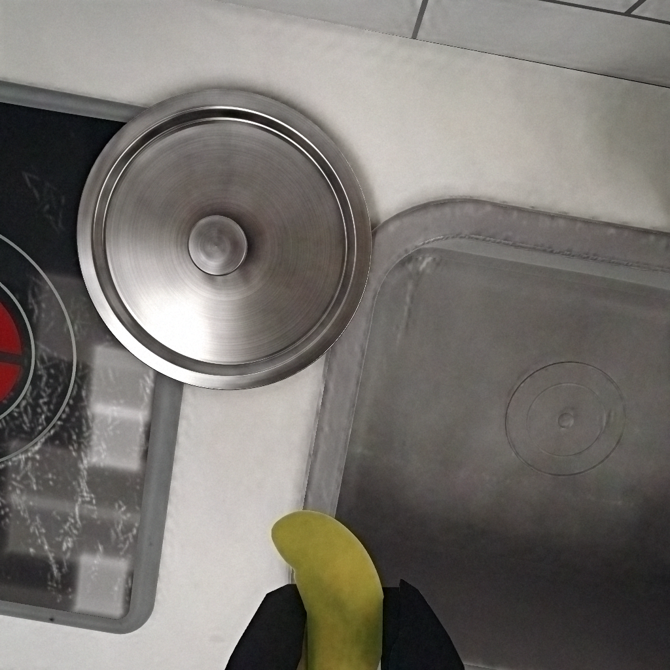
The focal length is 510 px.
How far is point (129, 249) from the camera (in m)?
0.171
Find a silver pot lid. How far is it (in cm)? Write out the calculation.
Location: (242, 186)
Edge pixels: (224, 89), (224, 389)
Apparent span = 389 - 89 = 300 px
Actual span ≈ 9.9 cm
Distance = focal length × actual span / apparent span = 510 × 9.9 / 300 = 16.8 cm
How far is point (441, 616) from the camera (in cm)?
21.7
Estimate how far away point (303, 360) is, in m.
0.174
